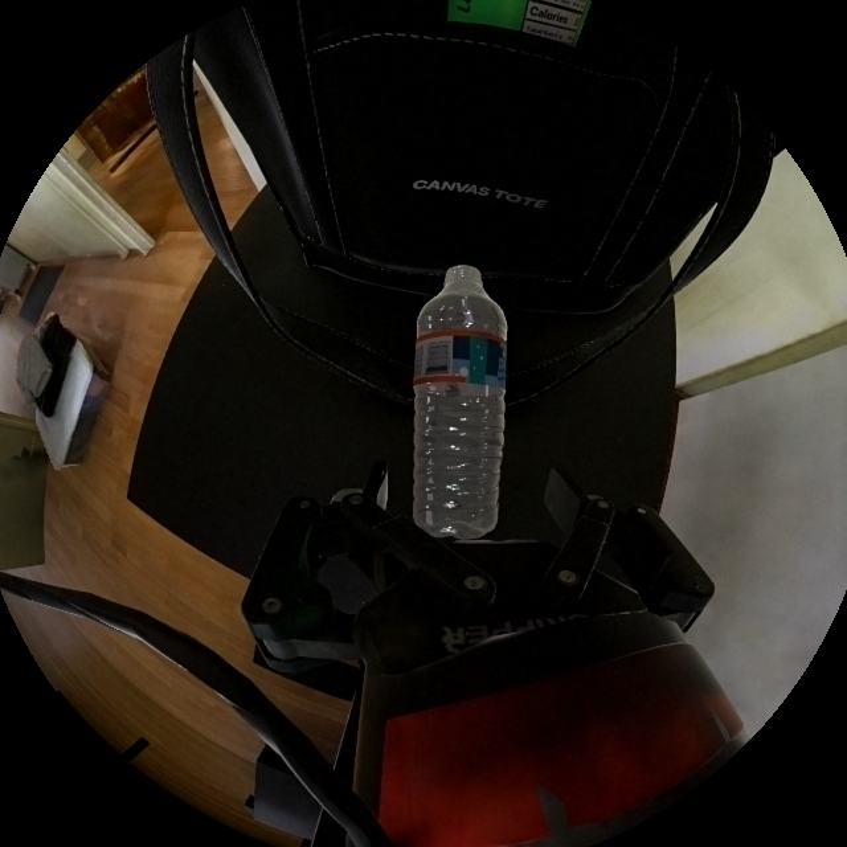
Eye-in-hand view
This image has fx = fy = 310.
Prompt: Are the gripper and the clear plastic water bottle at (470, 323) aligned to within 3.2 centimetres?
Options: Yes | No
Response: No

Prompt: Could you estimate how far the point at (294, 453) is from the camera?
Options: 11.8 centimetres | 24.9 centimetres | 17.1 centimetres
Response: 24.9 centimetres

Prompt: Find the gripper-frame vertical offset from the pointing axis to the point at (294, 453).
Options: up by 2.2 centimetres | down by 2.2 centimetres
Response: down by 2.2 centimetres

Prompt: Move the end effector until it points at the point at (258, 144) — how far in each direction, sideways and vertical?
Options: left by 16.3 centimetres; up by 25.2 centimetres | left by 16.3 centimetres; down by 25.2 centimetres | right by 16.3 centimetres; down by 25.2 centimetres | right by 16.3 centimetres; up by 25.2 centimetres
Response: left by 16.3 centimetres; up by 25.2 centimetres

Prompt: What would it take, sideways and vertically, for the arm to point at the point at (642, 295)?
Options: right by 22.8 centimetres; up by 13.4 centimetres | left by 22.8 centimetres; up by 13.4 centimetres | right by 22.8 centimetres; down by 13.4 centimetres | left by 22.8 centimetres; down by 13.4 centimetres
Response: right by 22.8 centimetres; up by 13.4 centimetres

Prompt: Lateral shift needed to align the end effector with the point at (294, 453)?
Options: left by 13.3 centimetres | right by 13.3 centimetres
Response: left by 13.3 centimetres

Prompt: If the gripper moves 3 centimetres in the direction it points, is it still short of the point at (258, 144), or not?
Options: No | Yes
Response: Yes

